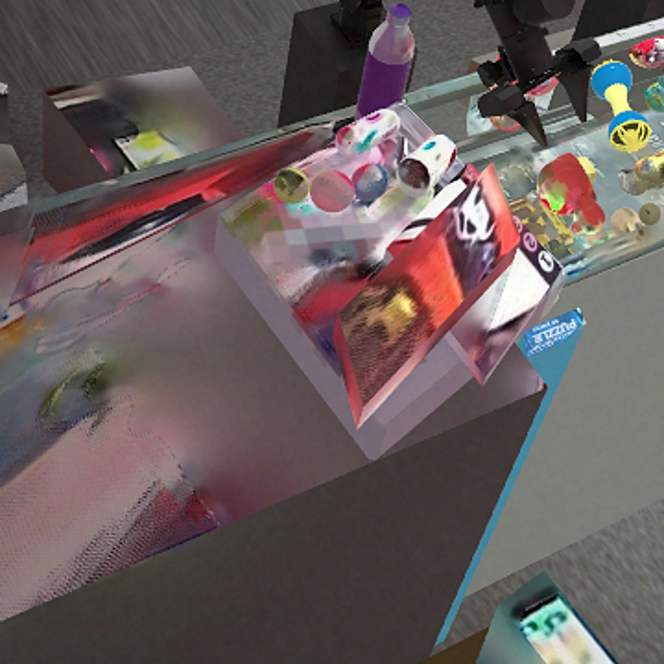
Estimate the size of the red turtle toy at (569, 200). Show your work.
Real size ≈ 11.3 cm
Edge pixels: (551, 162), (586, 234)
Apparent size = √((586 − 551)² + (234 − 162)²) = 80 px
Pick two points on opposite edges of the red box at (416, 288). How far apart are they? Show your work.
Real size ≈ 10.8 cm
Edge pixels: (389, 263), (454, 324)
Apparent size = √((454 − 389)² + (324 − 263)²) = 89 px
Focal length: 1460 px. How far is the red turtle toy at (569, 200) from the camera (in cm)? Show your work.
Distance from the camera = focal length × real size / apparent size = 1460 × 11.3 / 80 = 206.2 cm
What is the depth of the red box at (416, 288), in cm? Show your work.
Distance from the camera = focal length × real size / apparent size = 1460 × 10.8 / 89 = 177.2 cm
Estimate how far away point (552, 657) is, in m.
1.97
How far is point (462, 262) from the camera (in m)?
1.78
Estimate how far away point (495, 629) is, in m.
2.04
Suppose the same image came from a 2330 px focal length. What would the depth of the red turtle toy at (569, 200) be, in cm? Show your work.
Distance from the camera = focal length × real size / apparent size = 2330 × 11.3 / 80 = 329.1 cm
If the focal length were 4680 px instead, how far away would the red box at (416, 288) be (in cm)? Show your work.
Distance from the camera = focal length × real size / apparent size = 4680 × 10.8 / 89 = 567.9 cm
